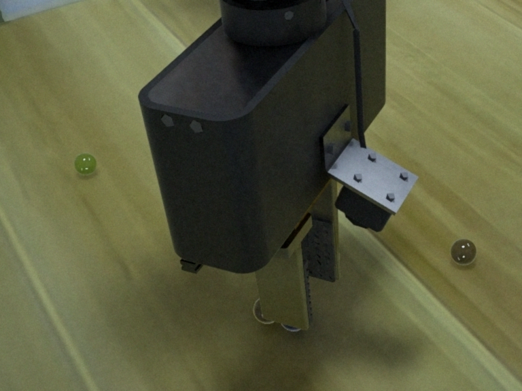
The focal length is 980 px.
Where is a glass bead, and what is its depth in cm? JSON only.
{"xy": [465, 256], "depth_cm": 53.0}
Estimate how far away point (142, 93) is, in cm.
35.8
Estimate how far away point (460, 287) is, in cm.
52.5
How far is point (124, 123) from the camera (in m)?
0.676
